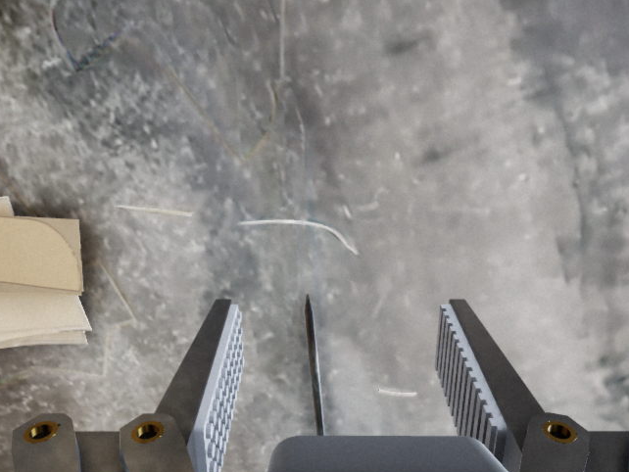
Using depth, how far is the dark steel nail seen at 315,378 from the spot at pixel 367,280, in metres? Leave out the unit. 0.052
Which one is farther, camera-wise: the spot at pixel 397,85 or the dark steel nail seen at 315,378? dark steel nail seen at 315,378
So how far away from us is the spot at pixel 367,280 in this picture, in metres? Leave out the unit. 0.236
